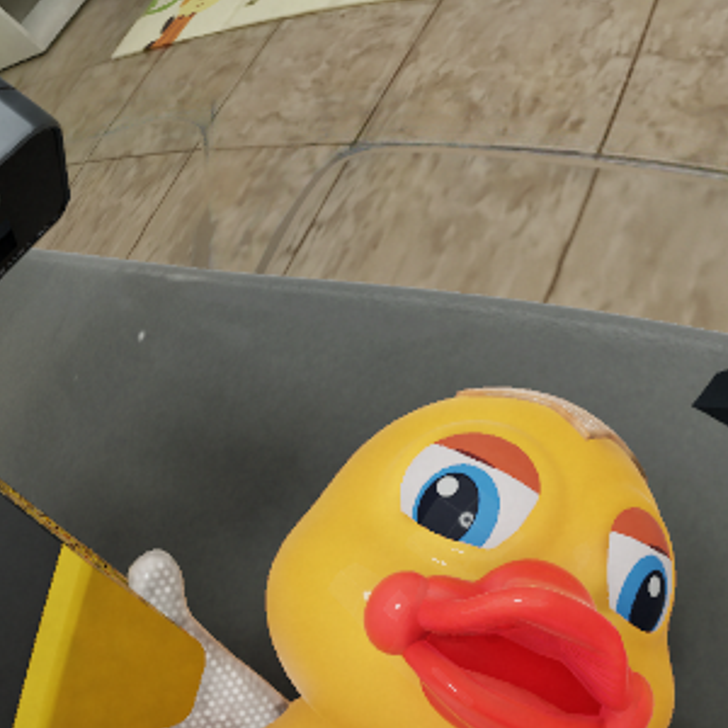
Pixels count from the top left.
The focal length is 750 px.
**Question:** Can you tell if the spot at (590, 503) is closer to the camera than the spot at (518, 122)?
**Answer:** Yes.

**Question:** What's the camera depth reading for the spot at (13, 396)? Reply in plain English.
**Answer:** The camera sees the spot at (13, 396) at a depth of 0.360 metres.

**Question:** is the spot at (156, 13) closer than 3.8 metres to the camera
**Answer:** Yes.

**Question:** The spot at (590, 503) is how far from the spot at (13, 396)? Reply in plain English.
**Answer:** The spot at (590, 503) lies at a distance from the spot at (13, 396) of about 0.324 metres.

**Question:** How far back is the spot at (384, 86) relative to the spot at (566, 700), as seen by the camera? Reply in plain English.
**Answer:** Seen from the camera, the spot at (384, 86) lies further off than the spot at (566, 700) by about 0.987 metres.

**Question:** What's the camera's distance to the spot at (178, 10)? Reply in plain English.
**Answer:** The spot at (178, 10) lies at roughly 1.656 metres from the camera.

